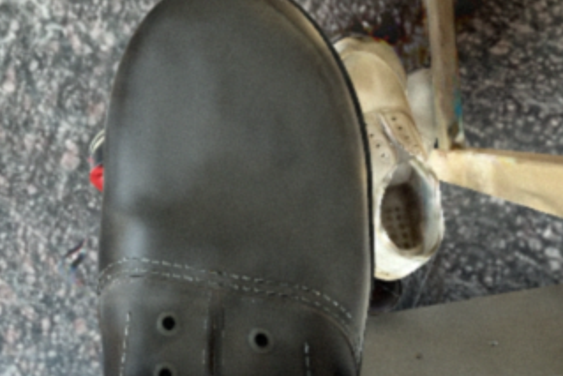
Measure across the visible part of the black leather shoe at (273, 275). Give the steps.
Real size ≈ 8.8 cm
Edges: (97, 265), (374, 282)
Apparent size = √((374 − 97)² + (282 − 265)²) = 278 px
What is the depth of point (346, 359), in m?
0.159
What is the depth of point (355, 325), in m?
0.164
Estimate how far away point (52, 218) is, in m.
0.727
